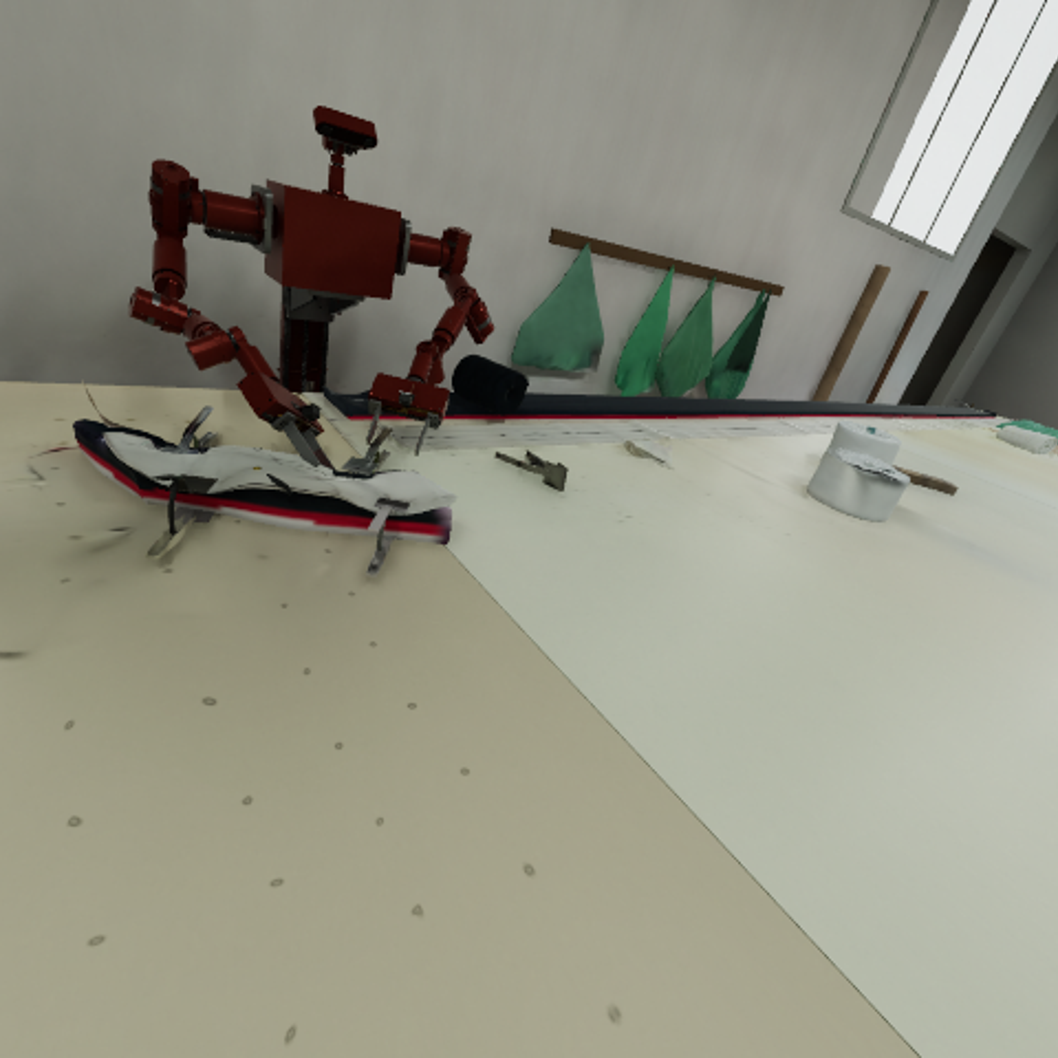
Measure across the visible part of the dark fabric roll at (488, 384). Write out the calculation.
Actual size ≈ 20.1 cm
Endpoints: (454, 370), (522, 398)
Size in pixels = √((522 - 454)² + (398 - 370)²) = 74 px
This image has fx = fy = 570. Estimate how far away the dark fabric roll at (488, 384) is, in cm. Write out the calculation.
Distance from the camera = focal length × actual size / size in pixels = 570 × 20.1 / 74 = 154.8 cm
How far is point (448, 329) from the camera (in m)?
1.40
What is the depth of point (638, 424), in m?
1.86
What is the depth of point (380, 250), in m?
1.53
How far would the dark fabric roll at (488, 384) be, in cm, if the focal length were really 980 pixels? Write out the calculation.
Distance from the camera = focal length × actual size / size in pixels = 980 × 20.1 / 74 = 266.2 cm
